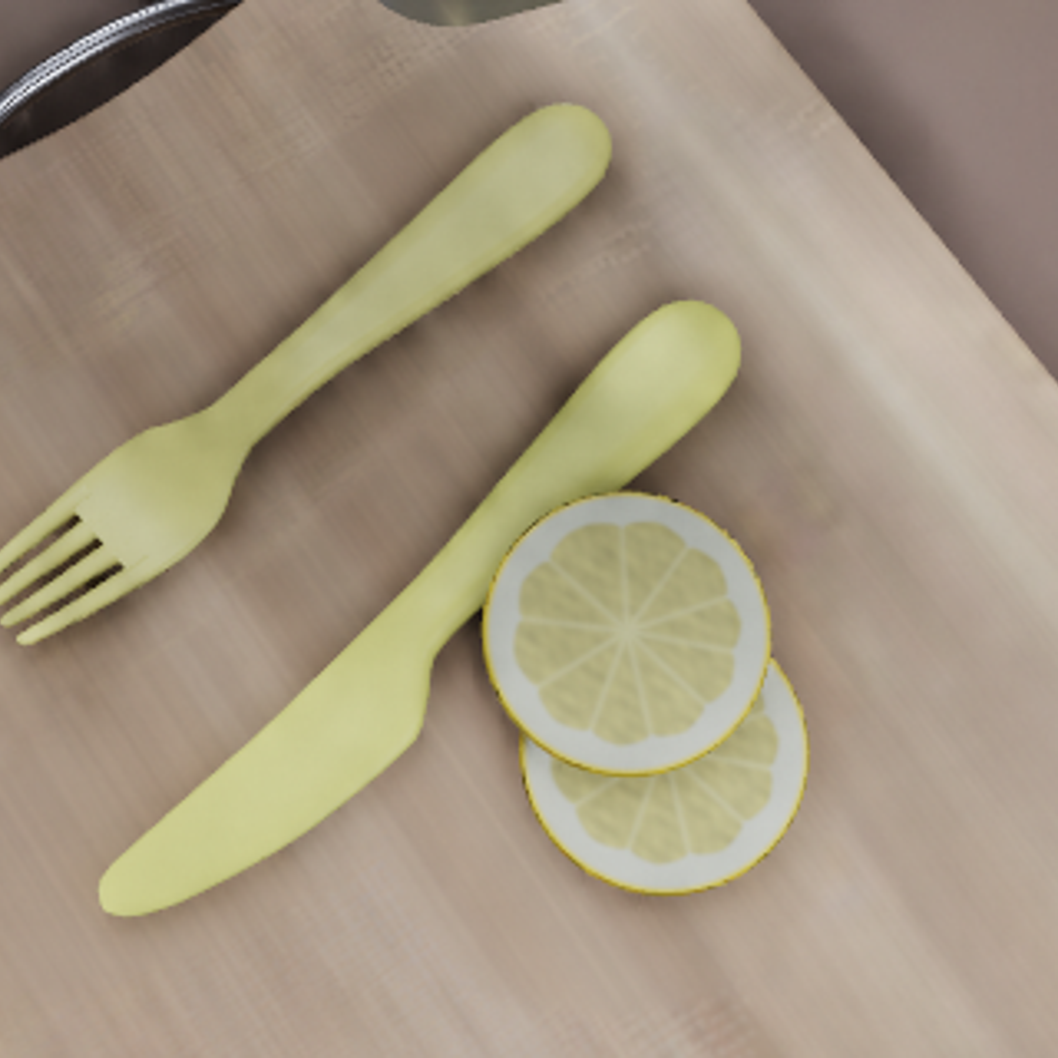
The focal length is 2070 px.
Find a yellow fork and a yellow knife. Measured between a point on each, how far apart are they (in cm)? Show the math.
Yellow fork: pixel (547, 163), depth ≈ 43.8 cm
Yellow knife: pixel (610, 451), depth ≈ 42.2 cm
Offset in the image plane ≈ 6.3 cm
Depth offset = 43.8 - 42.2 = 1.6 cm
Distance = sqrt(offset in the image plane^2 + depth offset^2) = sqrt(6.3^2 + 1.6^2) = 6.5 cm
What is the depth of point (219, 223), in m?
0.440
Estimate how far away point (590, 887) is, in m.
0.406
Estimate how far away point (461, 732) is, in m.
0.413
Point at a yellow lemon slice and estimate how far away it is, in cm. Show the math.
Pixel: (570, 643)
Opposite edges: (482, 634), (770, 634)
Apparent span = 770 - 482 = 288 px
Real span ≈ 5.7 cm
Depth = focal length * real span / apparent span = 2070 * 5.7 / 288 = 41.0 cm
